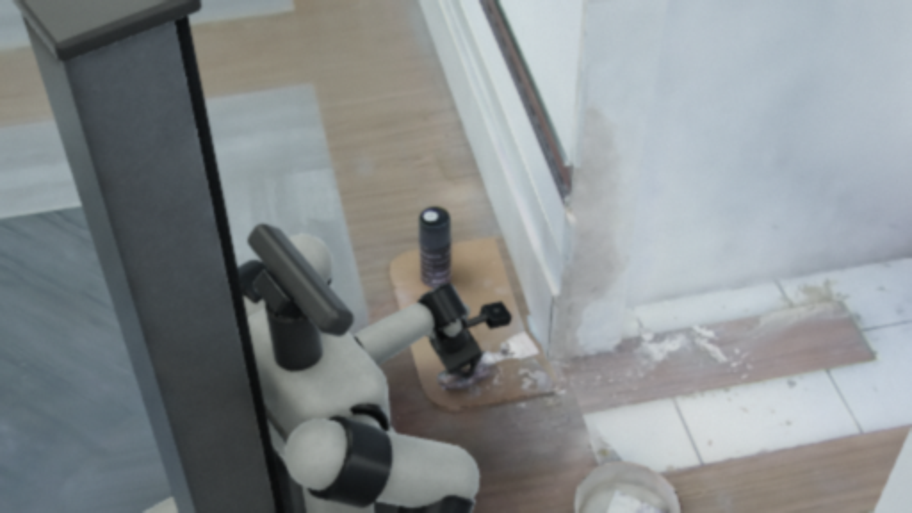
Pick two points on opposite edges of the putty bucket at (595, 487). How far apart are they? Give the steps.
Real size: about 15.8 cm
Edge pixels: (577, 487), (672, 487)
Size in the image = 672 - 577 = 95 px
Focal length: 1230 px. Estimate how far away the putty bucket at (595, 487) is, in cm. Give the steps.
Depth = focal length * real size / size in the image = 1230 * 15.8 / 95 = 204.6 cm
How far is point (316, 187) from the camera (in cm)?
263.5
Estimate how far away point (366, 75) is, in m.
2.90
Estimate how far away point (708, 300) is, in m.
2.41
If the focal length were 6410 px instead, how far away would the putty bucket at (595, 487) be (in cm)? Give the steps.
Depth = focal length * real size / size in the image = 6410 * 15.8 / 95 = 1066.1 cm
